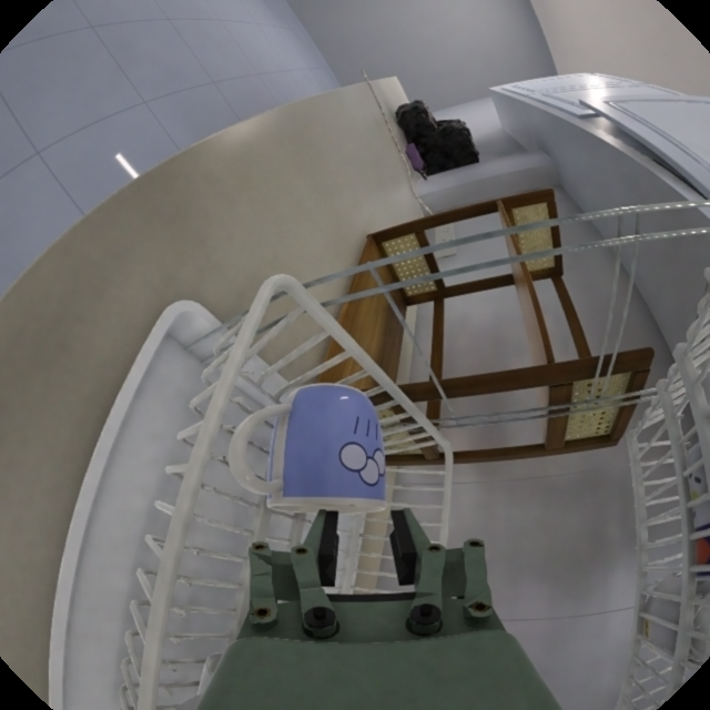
### In this wrist-cam shot, should you move up or down to point straight at the blue mug at (328, 445)?
up

### In this wrist-cam shot, should you move up or down to point straight at the surface at (308, 262)?
up

### In this wrist-cam shot, should you move up or down to point straight at the surface at (627, 377)?
up

